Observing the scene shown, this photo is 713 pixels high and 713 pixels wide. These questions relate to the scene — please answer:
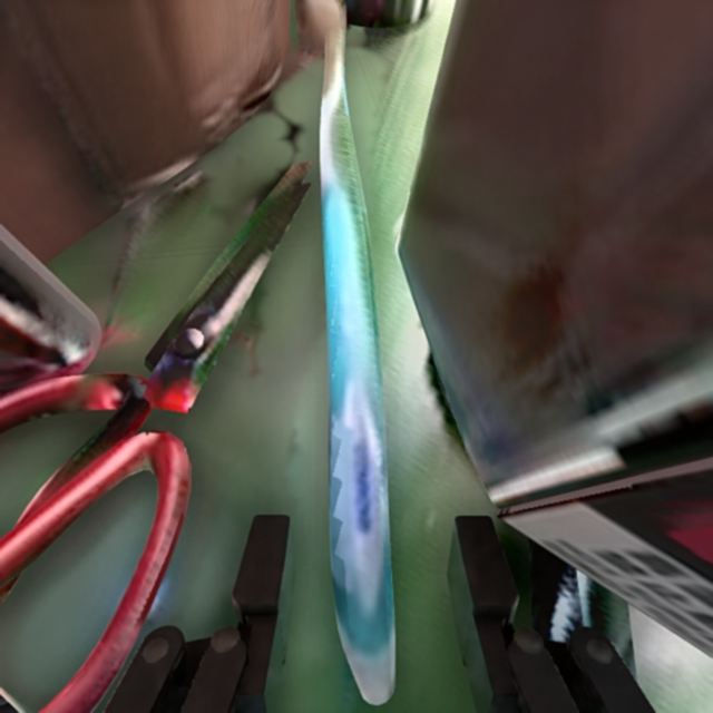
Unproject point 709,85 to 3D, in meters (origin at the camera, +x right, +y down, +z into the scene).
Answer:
(0.021, -0.016, 0.027)

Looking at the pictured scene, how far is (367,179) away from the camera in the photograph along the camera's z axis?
14.6 cm

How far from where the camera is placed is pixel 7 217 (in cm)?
10.9

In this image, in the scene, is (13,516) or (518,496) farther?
(13,516)

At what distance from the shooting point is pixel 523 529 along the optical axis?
7.3 cm

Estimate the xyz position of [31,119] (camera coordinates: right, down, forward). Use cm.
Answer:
(-6.9, -5.0, 9.9)

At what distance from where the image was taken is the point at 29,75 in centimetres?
9.3

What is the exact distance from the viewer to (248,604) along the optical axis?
0.252 ft

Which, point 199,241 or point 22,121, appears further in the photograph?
point 199,241

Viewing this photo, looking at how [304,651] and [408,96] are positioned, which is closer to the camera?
[304,651]

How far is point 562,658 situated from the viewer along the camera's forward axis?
0.074 m

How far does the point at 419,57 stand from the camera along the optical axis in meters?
0.168

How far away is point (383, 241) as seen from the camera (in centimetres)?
13.8

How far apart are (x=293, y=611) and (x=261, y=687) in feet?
0.111

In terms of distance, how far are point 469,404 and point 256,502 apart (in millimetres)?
60

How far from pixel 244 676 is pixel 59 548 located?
0.193ft

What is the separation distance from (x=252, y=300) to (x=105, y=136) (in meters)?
0.052
